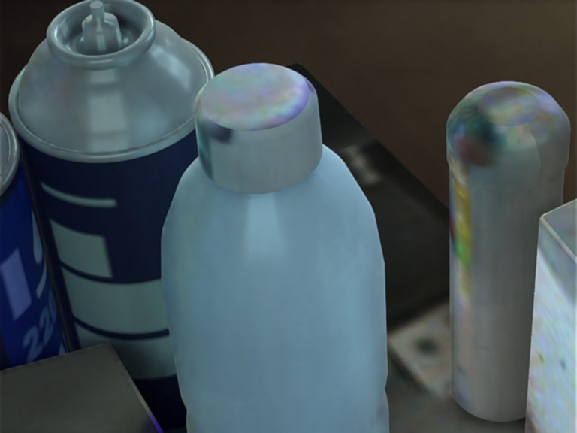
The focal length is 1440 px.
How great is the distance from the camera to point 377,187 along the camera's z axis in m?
0.628

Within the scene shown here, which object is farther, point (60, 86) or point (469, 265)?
point (469, 265)

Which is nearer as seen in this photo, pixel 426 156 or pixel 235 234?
pixel 235 234

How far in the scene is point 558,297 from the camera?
0.430 m

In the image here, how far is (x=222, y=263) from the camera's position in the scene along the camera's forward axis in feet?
1.249

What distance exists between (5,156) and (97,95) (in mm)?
34

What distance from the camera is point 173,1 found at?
4.681 feet

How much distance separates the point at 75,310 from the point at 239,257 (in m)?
0.137

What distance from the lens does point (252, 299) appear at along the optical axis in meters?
0.382

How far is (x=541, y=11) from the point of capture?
54.02 inches

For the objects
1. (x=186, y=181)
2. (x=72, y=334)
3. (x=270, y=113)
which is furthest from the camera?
(x=72, y=334)

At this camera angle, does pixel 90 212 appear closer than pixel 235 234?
No

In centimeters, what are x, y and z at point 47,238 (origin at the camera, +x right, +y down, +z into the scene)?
(-8.1, 0.7, 48.3)

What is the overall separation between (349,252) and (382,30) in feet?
3.281

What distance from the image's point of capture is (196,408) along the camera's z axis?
0.426 meters

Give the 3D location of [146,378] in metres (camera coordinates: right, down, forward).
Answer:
(-0.050, 0.058, 0.511)

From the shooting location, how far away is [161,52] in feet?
1.466

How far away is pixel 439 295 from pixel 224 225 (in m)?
0.216

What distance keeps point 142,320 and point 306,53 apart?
881 mm

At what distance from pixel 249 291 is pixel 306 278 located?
0.052 feet

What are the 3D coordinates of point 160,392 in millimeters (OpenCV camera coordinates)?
(-46, 63, 517)

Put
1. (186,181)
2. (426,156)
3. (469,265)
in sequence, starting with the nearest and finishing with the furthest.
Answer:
(186,181) → (469,265) → (426,156)

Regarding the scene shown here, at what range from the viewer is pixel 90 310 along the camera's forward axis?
49.2cm
